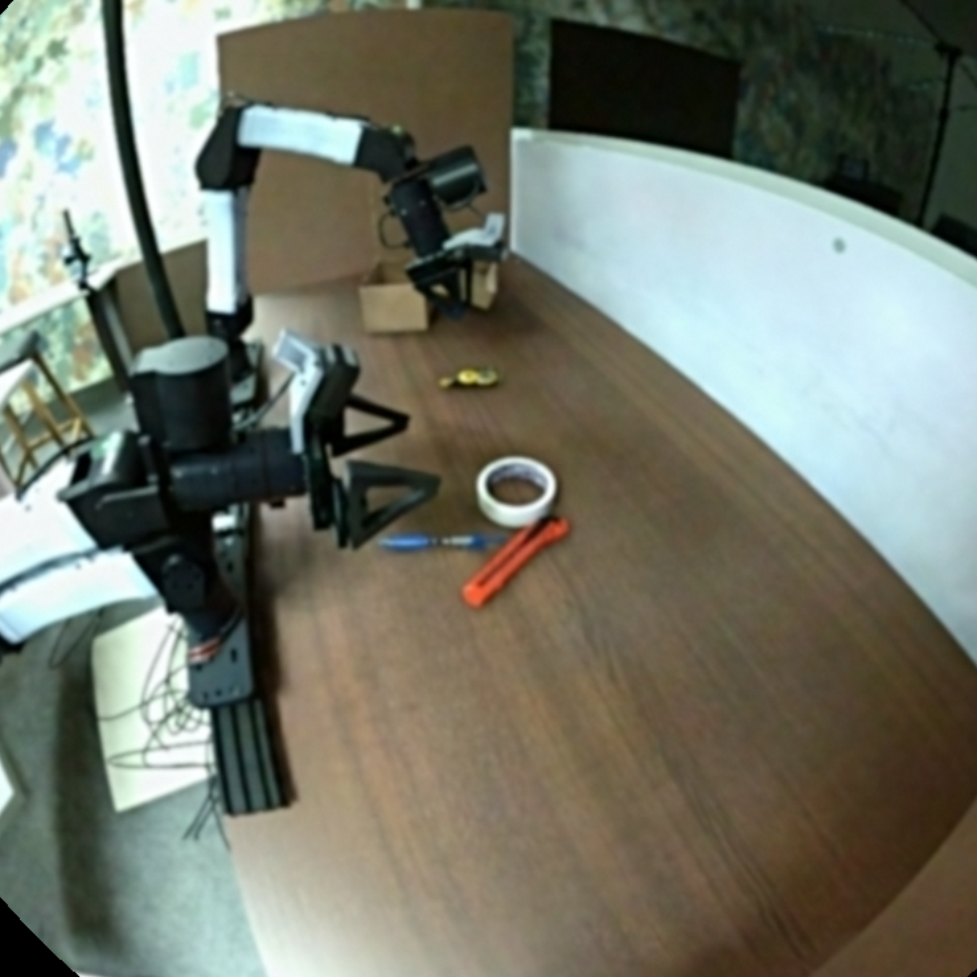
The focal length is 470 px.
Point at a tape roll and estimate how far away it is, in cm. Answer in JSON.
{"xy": [530, 471], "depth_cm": 59.6}
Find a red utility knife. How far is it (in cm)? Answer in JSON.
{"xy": [503, 566], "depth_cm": 49.2}
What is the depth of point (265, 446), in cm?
30.7
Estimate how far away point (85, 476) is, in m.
0.25
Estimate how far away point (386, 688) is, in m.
0.39
